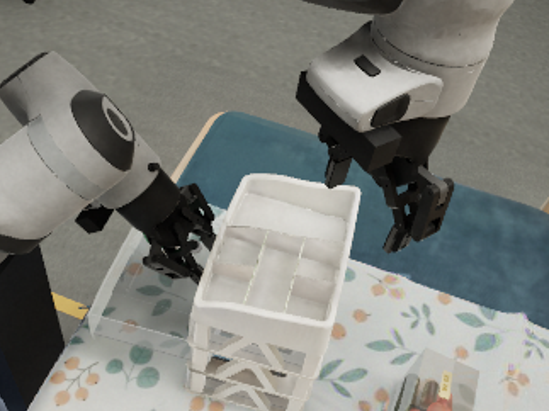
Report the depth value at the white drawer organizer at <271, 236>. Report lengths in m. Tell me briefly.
The camera is separated from the white drawer organizer at <271, 236> by 0.732 m.
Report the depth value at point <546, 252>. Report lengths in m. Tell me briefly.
The camera is separated from point <546, 252> by 1.072 m.
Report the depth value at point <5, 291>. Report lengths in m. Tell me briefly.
The camera is separated from point <5, 291> by 0.927 m.
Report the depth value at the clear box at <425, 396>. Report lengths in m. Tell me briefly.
The camera is separated from the clear box at <425, 396> by 0.723 m.
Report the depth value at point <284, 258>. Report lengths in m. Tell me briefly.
The camera is separated from point <284, 258> by 0.743 m.
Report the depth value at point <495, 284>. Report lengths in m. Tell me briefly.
The camera is separated from point <495, 284> by 1.006 m.
